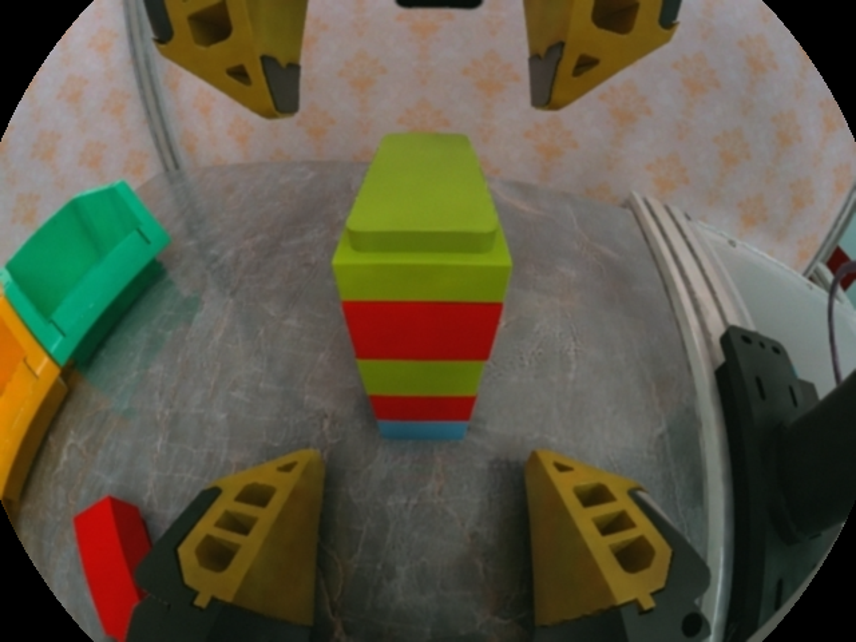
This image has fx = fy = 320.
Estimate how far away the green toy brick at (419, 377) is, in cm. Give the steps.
Physical size: about 3.1 cm
Endpoints: (361, 376), (479, 379)
Size in pixels = sqrt((479 - 361)^2 + (379 - 376)^2) = 118 px
Depth = focal length * physical size / size in pixels = 320 * 3.1 / 118 = 8.4 cm
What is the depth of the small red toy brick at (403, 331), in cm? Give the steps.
Physical size: about 3.1 cm
Endpoints: (349, 331), (496, 331)
Size in pixels = 496 - 349 = 147 px
Depth = focal length * physical size / size in pixels = 320 * 3.1 / 147 = 6.7 cm
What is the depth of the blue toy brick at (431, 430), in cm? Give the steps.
Physical size: about 3.1 cm
Endpoints: (380, 429), (465, 431)
Size in pixels = sqrt((465 - 380)^2 + (431 - 429)^2) = 85 px
Depth = focal length * physical size / size in pixels = 320 * 3.1 / 85 = 11.7 cm
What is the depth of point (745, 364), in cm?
11.4
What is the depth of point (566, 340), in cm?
15.2
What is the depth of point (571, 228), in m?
0.222
